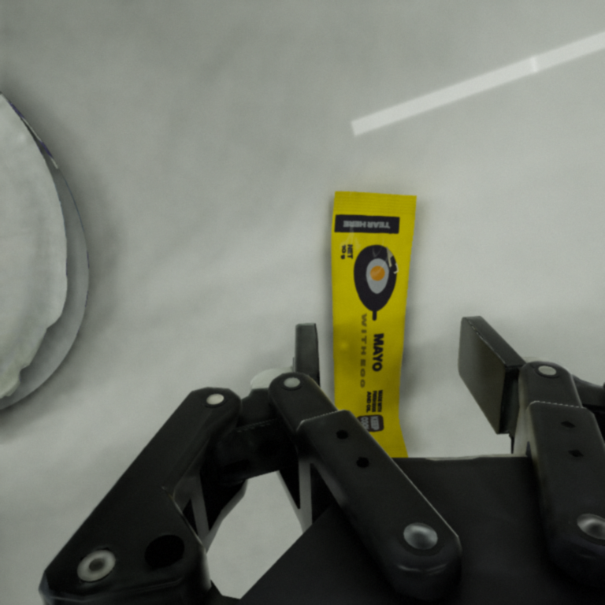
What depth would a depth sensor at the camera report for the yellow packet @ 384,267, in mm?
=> 173 mm
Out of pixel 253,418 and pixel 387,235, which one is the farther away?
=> pixel 387,235
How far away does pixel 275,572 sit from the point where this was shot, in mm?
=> 76 mm
